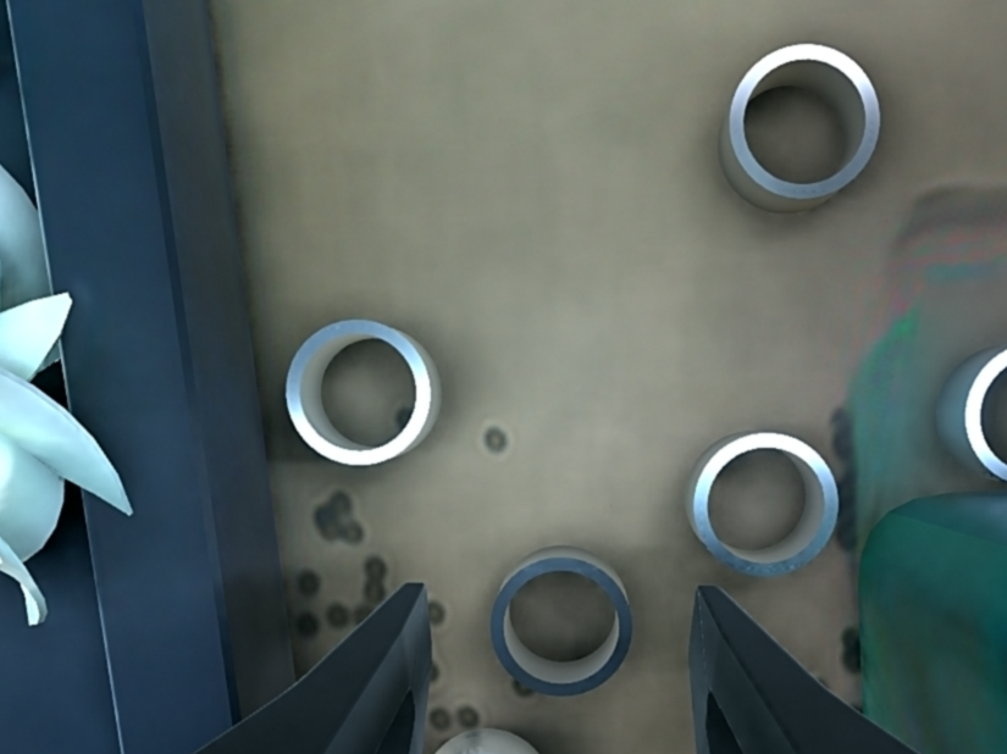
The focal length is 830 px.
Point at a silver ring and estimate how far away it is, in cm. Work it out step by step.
Location: (584, 674)
Endpoints: (561, 545), (561, 696)
Size in the image = 696 - 545 = 151 px
True size ≈ 2.5 cm
Distance from the camera = focal length × true size / size in the image = 830 × 2.5 / 151 = 13.7 cm
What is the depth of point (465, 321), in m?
0.145
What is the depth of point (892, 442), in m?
0.145
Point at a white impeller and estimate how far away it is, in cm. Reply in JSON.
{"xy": [26, 472], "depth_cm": 11.2}
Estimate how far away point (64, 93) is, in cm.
11.3
